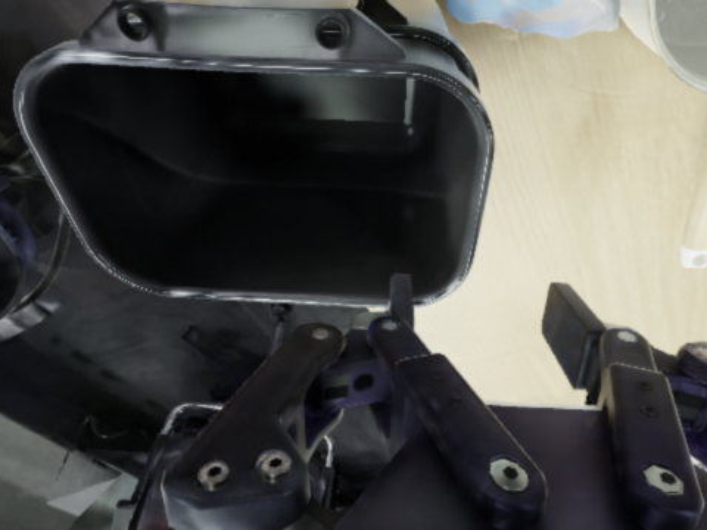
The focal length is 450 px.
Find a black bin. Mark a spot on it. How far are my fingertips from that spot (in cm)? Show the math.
Where the fingertips would meet: at (475, 297), depth ≈ 17.3 cm
Black bin: at (237, 140), depth ≈ 34.8 cm
Ahead = object depth - fingertip depth = 34.8 - 17.3 = 17.5 cm
Right of the fingertips ≈ -15.0 cm
Down from the fingertips ≈ -10.8 cm
Straight-line distance = √(ahead² + right² + down²) = √(17.5² + (-15.0)² + (-10.8)²) = 25.5 cm
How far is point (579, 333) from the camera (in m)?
0.138
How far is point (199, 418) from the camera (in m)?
1.534
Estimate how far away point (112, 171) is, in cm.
23.3
